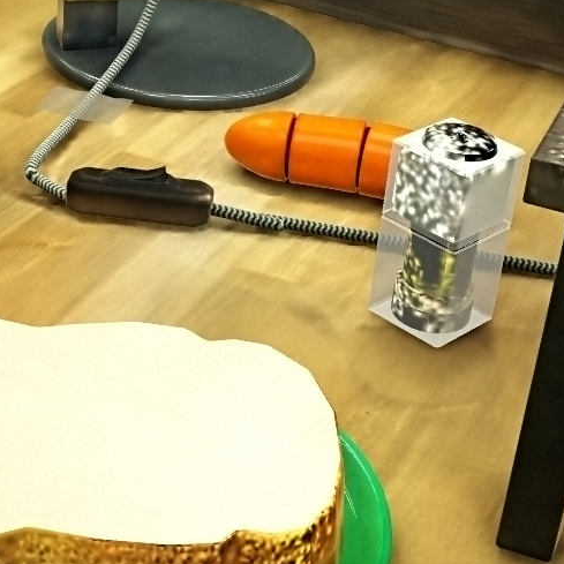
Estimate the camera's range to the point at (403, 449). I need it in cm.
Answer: 54.6 cm.
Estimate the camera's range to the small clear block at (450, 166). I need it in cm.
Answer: 57.0 cm.
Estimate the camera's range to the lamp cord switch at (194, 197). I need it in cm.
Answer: 66.2 cm.
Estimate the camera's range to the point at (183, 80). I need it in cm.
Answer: 78.6 cm.
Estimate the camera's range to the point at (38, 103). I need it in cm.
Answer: 76.5 cm.
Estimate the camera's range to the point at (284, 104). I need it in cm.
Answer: 79.5 cm.
